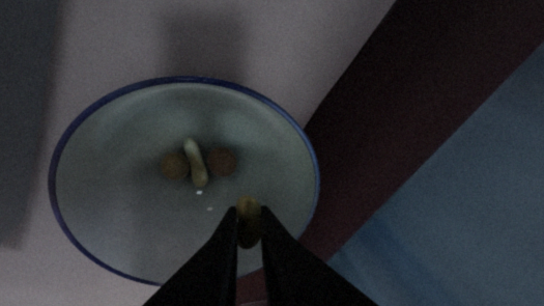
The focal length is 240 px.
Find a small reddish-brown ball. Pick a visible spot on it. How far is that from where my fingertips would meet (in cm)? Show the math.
Where the fingertips would meet: at (248, 215), depth ≈ 11.8 cm
Small reddish-brown ball: at (221, 157), depth ≈ 16.8 cm
Ahead = object depth - fingertip depth = 16.8 - 11.8 = 5.0 cm
Right of the fingertips ≈ -1.9 cm
Down from the fingertips ≈ -3.2 cm
Distance = √(ahead² + right² + down²) = √(5.0² + (-1.9)² + (-3.2)²) = 6.2 cm
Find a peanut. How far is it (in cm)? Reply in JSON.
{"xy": [245, 235], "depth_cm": 11.3}
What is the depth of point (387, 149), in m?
0.224
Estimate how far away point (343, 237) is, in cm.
28.4
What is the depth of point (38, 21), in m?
0.117
